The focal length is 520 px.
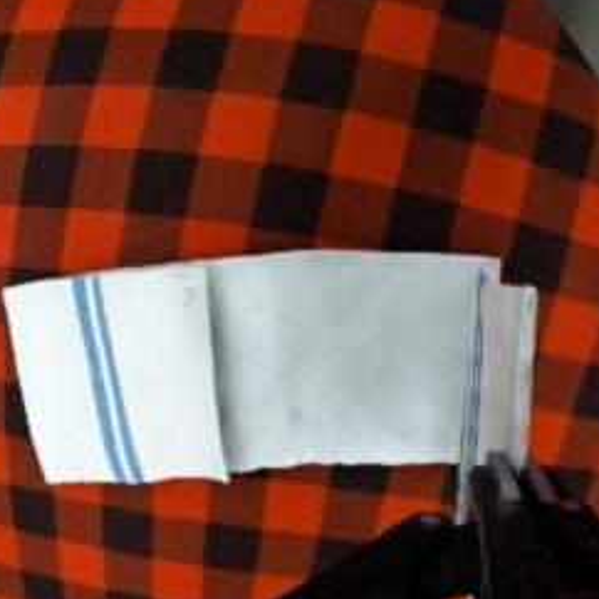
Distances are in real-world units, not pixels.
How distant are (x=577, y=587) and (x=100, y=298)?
282 mm

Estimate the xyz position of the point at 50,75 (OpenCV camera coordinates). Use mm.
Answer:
(-171, -156, 304)

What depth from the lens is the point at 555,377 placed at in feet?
1.045

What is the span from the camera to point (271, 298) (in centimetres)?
30.9

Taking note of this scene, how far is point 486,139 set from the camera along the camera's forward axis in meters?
0.302

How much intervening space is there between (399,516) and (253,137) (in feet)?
0.889

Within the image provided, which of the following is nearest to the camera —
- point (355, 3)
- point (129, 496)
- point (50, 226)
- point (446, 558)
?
point (446, 558)

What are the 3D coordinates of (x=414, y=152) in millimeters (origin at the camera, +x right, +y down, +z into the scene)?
(67, -92, 305)

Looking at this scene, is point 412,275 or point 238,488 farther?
point 238,488

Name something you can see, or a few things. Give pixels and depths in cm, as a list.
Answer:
- white tea towel (404, 377): 31.9 cm

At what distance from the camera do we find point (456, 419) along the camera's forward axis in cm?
32.1

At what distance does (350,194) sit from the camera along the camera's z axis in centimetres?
30.9

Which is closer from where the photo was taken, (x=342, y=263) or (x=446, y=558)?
(x=446, y=558)

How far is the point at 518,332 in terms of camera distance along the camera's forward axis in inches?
5.16

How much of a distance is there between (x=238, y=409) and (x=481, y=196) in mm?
203

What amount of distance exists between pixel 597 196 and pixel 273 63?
22.6cm

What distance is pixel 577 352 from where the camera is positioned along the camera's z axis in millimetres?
316

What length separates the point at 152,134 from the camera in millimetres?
308
